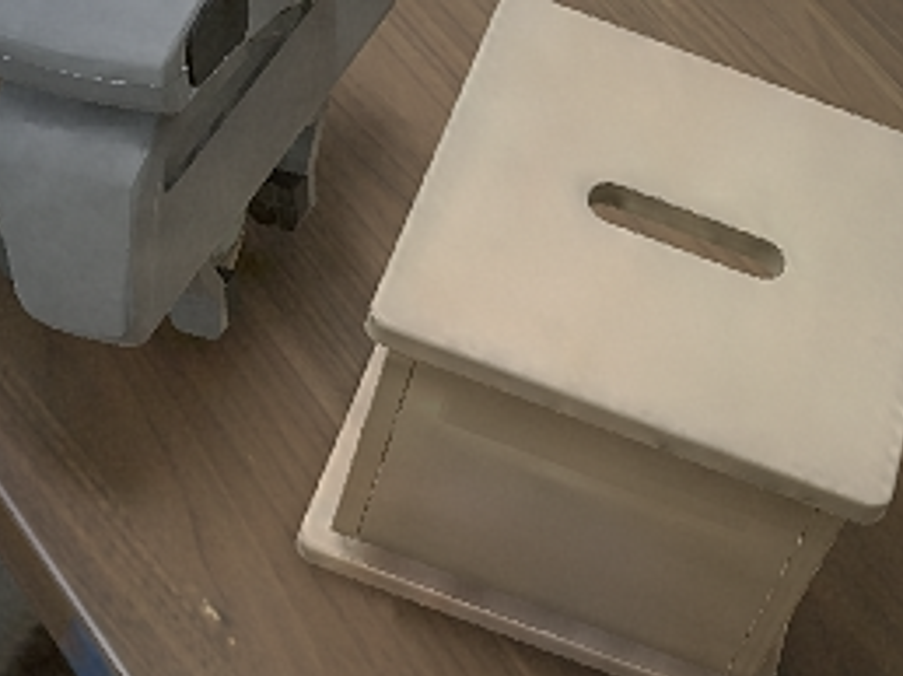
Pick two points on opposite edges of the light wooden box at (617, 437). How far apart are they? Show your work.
True size ≈ 18.2 cm
Edges: (540, 647), (751, 77)
Size in the image = √((751 - 540)² + (647 - 77)²) = 608 px
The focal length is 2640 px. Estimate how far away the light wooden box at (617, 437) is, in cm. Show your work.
Depth = focal length · true size / size in the image = 2640 · 18.2 / 608 = 79.0 cm
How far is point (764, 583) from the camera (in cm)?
75.3
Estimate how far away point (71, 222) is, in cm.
71.6
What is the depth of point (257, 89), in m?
0.772
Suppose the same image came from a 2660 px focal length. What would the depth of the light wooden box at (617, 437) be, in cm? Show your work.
Depth = focal length · true size / size in the image = 2660 · 18.2 / 608 = 79.6 cm
